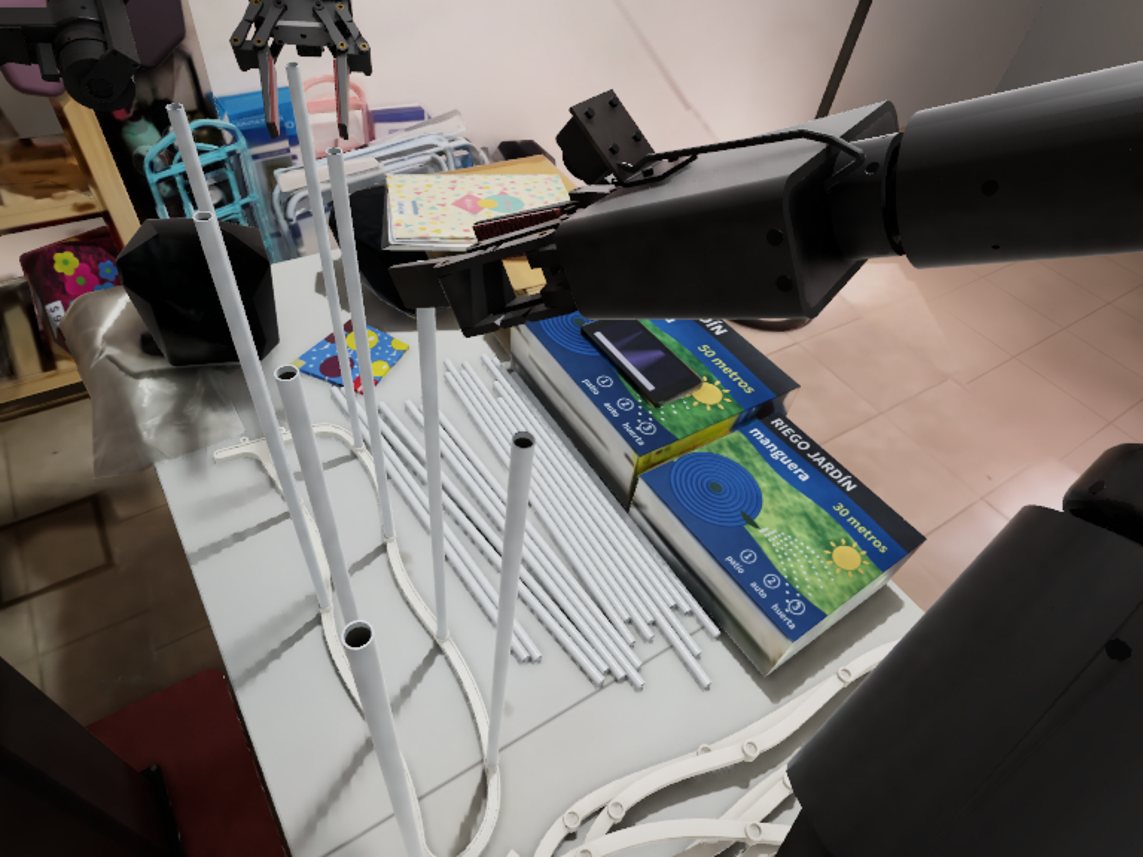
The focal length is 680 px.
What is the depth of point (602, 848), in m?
0.582
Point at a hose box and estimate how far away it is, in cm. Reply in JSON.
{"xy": [741, 539], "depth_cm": 78.0}
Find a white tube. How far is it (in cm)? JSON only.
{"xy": [386, 746], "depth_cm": 31.7}
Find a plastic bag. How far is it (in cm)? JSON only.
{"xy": [149, 417], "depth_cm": 90.3}
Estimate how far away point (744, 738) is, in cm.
71.0
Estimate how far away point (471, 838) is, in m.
0.631
